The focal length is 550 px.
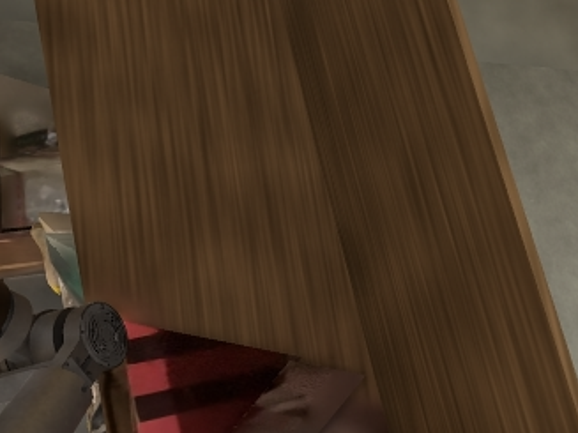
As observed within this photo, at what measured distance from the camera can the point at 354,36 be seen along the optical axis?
77.5 centimetres

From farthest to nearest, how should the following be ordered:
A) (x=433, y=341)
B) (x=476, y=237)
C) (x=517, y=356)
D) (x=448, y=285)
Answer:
(x=433, y=341), (x=448, y=285), (x=476, y=237), (x=517, y=356)

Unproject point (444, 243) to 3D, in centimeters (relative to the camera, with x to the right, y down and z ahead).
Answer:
(17.7, 3.0, 60.2)

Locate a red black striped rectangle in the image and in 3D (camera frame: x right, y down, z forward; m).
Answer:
(182, 414), at (-0.142, 0.273, 0.759)

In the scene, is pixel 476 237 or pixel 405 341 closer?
pixel 476 237

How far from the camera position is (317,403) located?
79.2 centimetres

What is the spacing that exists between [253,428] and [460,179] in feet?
1.490

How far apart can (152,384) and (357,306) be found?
325 mm

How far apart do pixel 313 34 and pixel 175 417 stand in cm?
61.6

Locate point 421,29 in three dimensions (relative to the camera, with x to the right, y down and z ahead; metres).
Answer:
(0.147, -0.200, 0.609)

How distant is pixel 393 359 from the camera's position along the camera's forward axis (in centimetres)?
76.5

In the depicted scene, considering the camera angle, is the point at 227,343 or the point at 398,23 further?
the point at 227,343

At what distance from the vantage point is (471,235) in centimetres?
55.2

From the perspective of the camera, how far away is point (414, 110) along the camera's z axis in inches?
25.17

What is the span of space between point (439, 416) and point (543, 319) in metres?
0.258

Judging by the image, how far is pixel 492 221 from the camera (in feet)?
1.690

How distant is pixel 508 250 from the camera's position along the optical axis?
495mm

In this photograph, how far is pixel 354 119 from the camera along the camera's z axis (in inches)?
31.68
